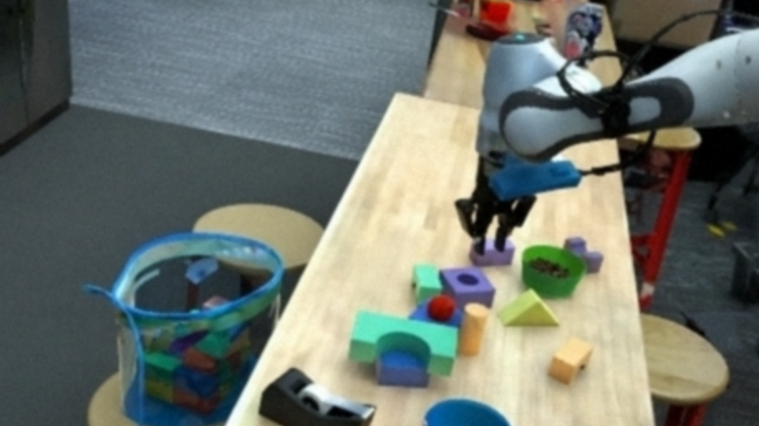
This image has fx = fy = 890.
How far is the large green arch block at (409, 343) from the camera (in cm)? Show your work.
Real size ≈ 15.1 cm
Opposite edges: (351, 333), (455, 352)
Apparent size = √((455 - 351)² + (352 - 333)²) = 106 px
Distance from the camera = focal length · real size / apparent size = 890 · 15.1 / 106 = 126.8 cm
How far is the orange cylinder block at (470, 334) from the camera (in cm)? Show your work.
Real size ≈ 8.6 cm
Opposite edges: (466, 356), (478, 303)
Apparent size = √((478 - 466)² + (356 - 303)²) = 54 px
Distance from the camera = focal length · real size / apparent size = 890 · 8.6 / 54 = 141.7 cm
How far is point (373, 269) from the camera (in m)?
1.582
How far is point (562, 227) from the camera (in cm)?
184.8
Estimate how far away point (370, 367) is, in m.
1.340
